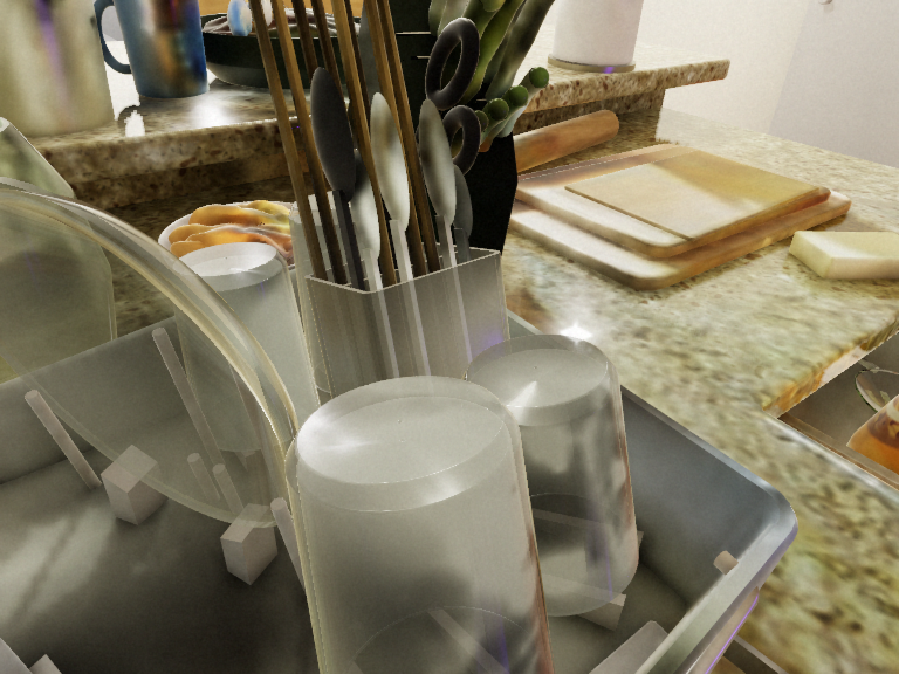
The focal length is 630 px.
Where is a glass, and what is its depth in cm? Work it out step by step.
Pixel: (448, 572)
Opposite edges: (298, 552), (532, 517)
Size in pixels = sqrt((532 - 298)^2 + (552 - 517)^2) = 237 px
Actual size: about 7.1 cm
Depth = focal length * actual size / size in pixels = 630 * 7.1 / 237 = 18.9 cm
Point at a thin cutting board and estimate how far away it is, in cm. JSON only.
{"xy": [684, 180], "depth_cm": 77.7}
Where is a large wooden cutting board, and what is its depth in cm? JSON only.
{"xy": [734, 246], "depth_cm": 66.2}
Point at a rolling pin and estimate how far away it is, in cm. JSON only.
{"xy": [540, 150], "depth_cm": 86.5}
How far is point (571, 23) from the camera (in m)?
0.95
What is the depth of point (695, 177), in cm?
79.1
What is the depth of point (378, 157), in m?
0.27
